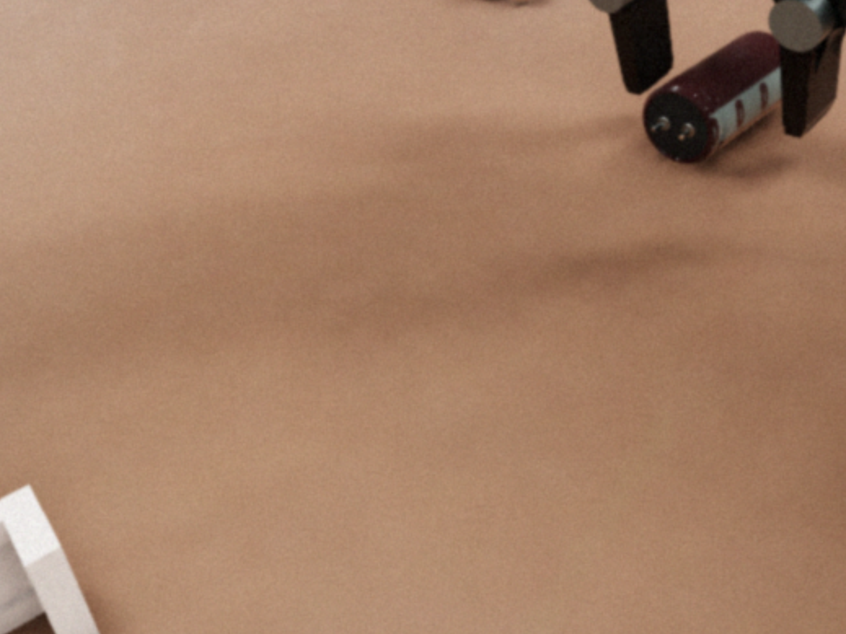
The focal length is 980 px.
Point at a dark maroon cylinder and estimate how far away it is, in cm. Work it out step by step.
Position in the image: (682, 126)
Endpoints: (696, 63), (739, 132)
Apparent span = √((739 - 696)² + (132 - 63)²) = 81 px
Physical span ≈ 2.9 cm
Distance from the camera = focal length · physical span / apparent span = 980 · 2.9 / 81 = 35.1 cm
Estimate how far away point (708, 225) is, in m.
0.315
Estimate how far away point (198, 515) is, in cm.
23.4
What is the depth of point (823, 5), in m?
0.294
